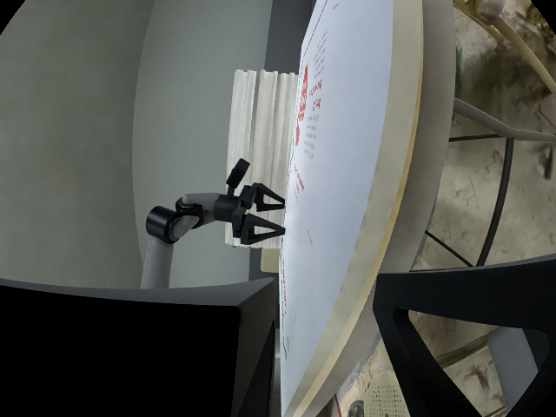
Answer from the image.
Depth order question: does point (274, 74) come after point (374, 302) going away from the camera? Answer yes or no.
Yes
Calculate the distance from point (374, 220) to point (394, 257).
Estimated: 0.035 m.
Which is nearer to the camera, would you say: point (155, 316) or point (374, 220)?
Point (155, 316) is nearer the lens.
